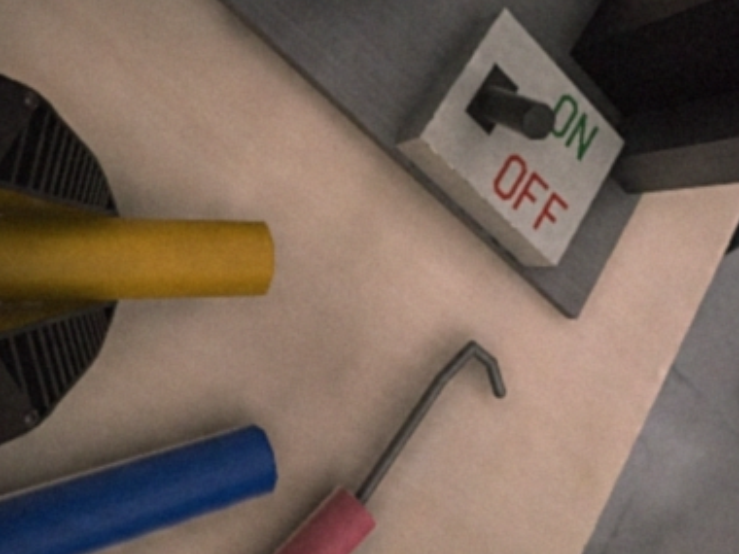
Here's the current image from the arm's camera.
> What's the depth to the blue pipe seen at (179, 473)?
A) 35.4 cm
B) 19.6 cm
B)
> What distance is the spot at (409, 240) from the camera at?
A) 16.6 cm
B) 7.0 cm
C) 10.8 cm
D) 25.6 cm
D)
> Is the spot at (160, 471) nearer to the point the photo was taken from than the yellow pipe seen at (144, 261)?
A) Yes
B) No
B)
